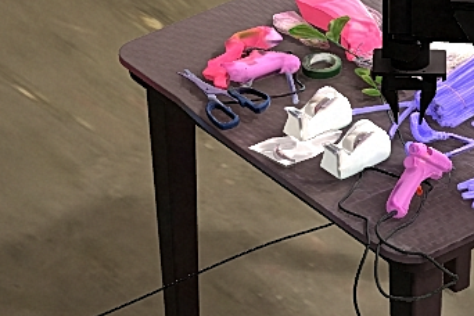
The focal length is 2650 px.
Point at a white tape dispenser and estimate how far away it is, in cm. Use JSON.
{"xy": [379, 143], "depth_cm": 378.0}
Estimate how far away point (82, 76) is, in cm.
538.3
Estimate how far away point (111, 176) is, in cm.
507.1
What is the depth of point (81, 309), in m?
4.716
